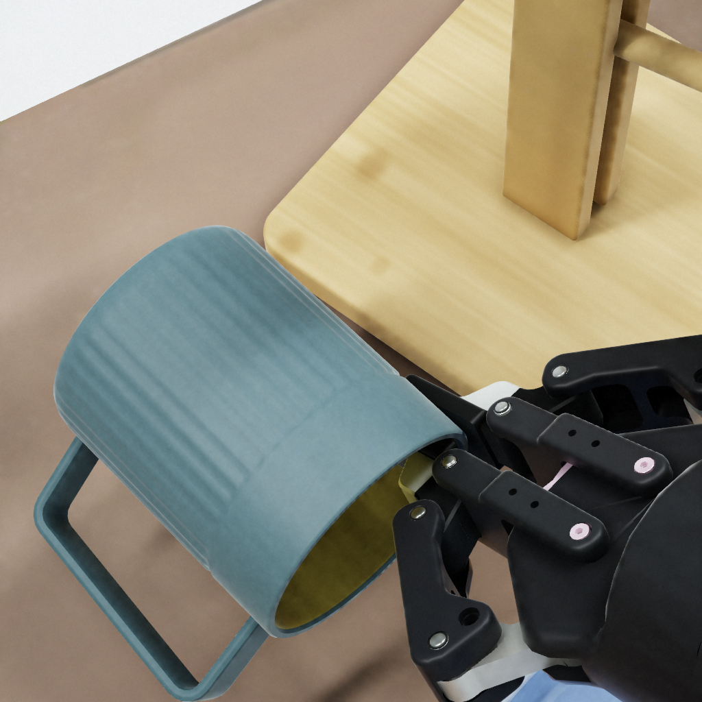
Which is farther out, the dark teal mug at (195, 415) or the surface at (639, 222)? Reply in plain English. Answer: the surface at (639, 222)
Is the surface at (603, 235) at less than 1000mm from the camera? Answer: yes
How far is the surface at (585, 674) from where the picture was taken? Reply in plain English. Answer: That's 469mm.
